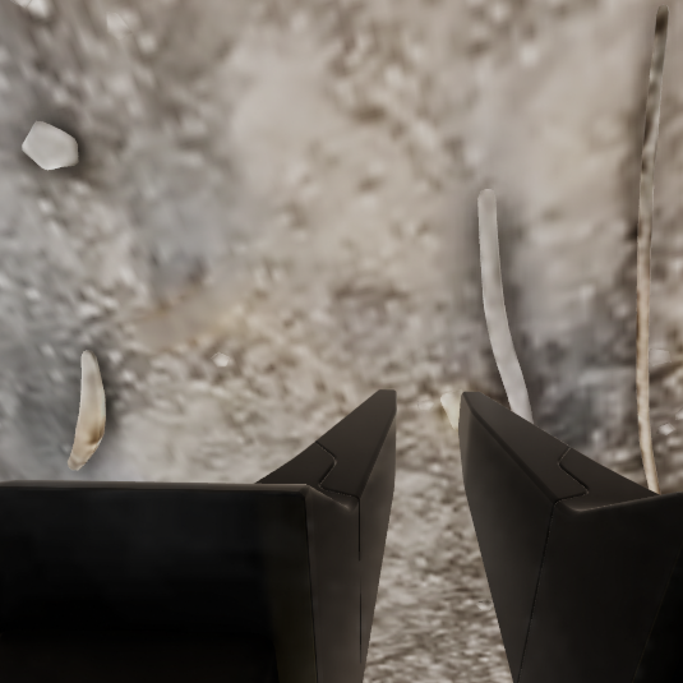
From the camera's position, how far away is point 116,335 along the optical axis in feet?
0.548

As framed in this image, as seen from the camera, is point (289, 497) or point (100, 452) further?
point (100, 452)

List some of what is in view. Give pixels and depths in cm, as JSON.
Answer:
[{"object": "long thin brown twig", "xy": [647, 218], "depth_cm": 12.3}, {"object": "short cream twig", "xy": [91, 421], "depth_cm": 17.3}, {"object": "pale flat pebble", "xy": [64, 151], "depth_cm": 14.3}, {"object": "bent grey twig", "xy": [497, 322], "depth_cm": 13.8}]

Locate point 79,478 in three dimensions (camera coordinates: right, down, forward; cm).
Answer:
(-9.6, 5.2, 19.2)

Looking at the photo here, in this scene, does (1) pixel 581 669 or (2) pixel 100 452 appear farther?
(2) pixel 100 452

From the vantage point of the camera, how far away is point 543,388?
0.149 metres

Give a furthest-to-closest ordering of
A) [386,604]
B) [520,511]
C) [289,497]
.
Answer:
1. [386,604]
2. [520,511]
3. [289,497]

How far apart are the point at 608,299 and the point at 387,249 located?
65mm

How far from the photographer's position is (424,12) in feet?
0.397

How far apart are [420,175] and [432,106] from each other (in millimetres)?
16

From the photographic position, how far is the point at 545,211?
0.131 m

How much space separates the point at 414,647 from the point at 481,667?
3.2cm

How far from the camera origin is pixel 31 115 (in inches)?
5.77

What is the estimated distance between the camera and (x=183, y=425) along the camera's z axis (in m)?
0.176

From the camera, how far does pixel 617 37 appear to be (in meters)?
0.115

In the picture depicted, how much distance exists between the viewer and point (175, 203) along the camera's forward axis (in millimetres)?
148

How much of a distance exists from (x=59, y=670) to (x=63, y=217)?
142 millimetres

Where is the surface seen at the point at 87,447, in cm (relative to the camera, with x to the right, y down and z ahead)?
(-8.6, 3.8, 17.8)
